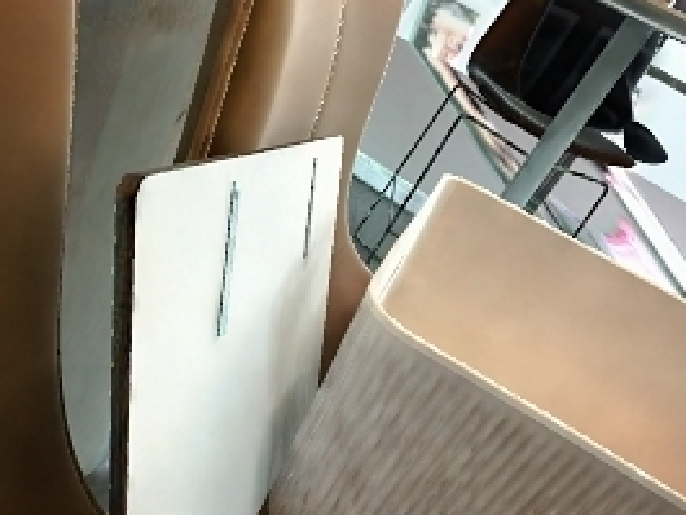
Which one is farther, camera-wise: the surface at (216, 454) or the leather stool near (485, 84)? leather stool near (485, 84)
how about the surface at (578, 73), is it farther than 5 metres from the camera no
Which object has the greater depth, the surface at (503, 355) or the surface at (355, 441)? surface at (503, 355)
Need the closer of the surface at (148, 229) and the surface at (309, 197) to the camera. surface at (148, 229)
